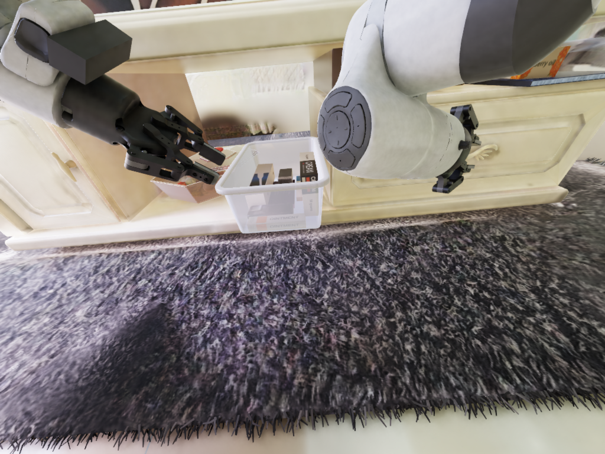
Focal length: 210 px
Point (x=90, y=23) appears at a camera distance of 0.21 metres.
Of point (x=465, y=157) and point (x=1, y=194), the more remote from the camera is point (x=1, y=194).
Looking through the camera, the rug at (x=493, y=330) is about 0.32 metres away.
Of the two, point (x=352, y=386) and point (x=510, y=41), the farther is point (x=352, y=386).
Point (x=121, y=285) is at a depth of 0.45 metres.
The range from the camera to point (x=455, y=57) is 0.15 metres.
